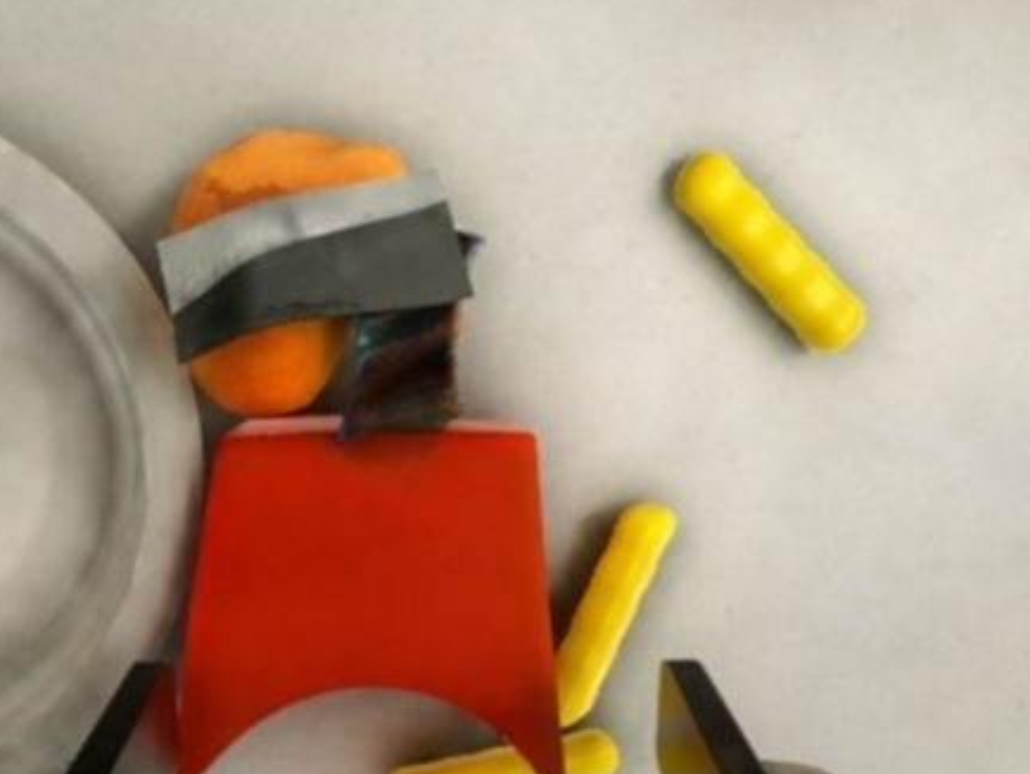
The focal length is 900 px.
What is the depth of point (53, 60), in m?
0.188
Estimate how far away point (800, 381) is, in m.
0.201
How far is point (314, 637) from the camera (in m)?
0.170
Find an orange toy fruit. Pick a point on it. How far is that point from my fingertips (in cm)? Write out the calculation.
Where the fingertips would meet: at (416, 669), depth ≈ 17.5 cm
Orange toy fruit: at (307, 262), depth ≈ 14.2 cm
Ahead = object depth - fingertip depth = 14.2 - 17.5 = -3.3 cm
Right of the fingertips ≈ -1.7 cm
Down from the fingertips ≈ -7.4 cm
Straight-line distance = sqrt(ahead^2 + right^2 + down^2) = sqrt((-3.3)^2 + (-1.7)^2 + (-7.4)^2) = 8.3 cm
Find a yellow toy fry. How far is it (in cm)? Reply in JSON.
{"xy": [656, 525], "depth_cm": 19.0}
